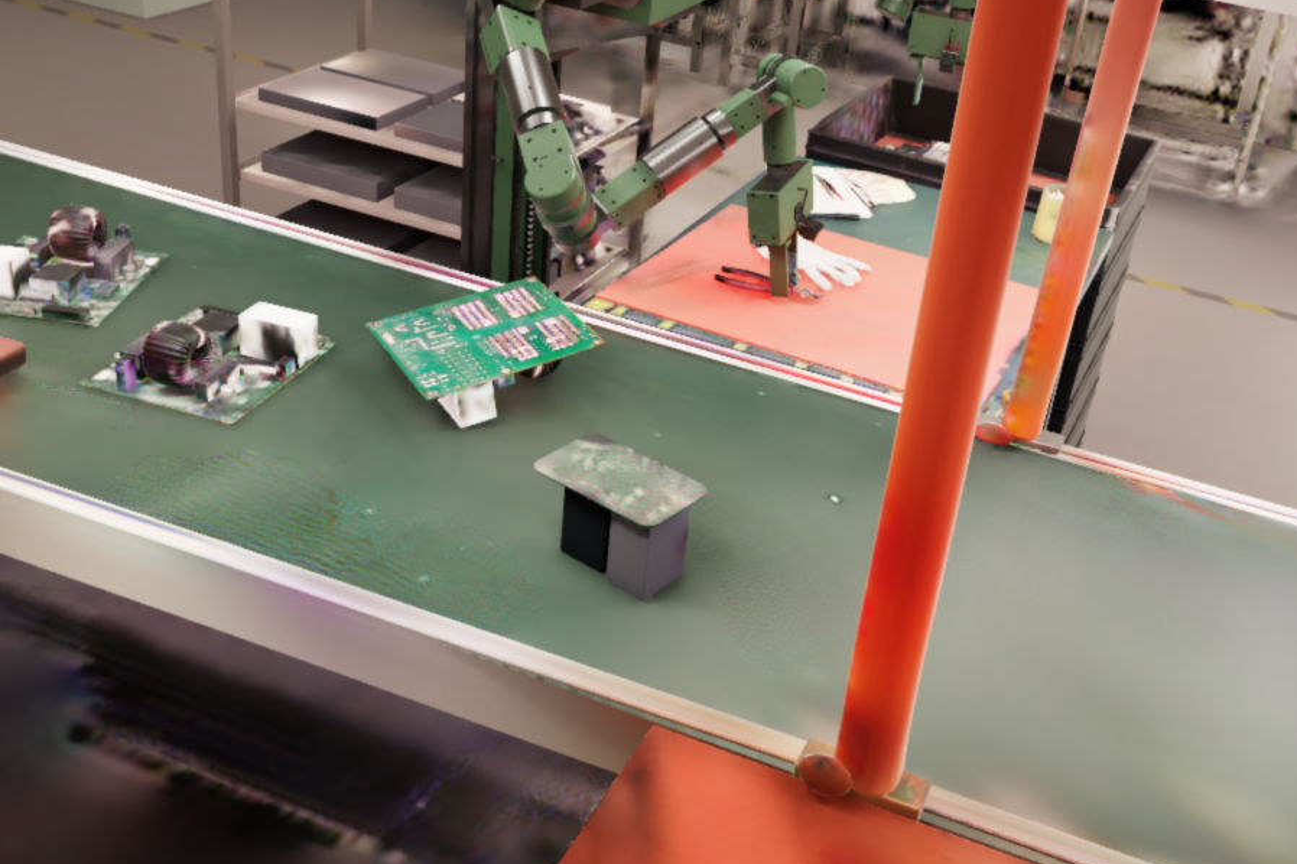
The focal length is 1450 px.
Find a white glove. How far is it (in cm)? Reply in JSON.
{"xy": [826, 260], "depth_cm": 208.1}
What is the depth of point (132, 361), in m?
1.55
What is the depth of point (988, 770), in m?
1.20
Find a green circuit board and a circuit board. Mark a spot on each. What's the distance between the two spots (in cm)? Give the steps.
Green circuit board: at (520, 315), depth: about 168.0 cm
Circuit board: at (266, 347), depth: about 164.7 cm
Gap in the image plane: about 28.6 cm
Depth gap = 168.0 - 164.7 = 3.3 cm
Straight-line distance = sqrt(gap in the image plane^2 + depth gap^2) = sqrt(28.6^2 + 3.3^2) = 28.8 cm
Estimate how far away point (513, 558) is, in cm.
138.4
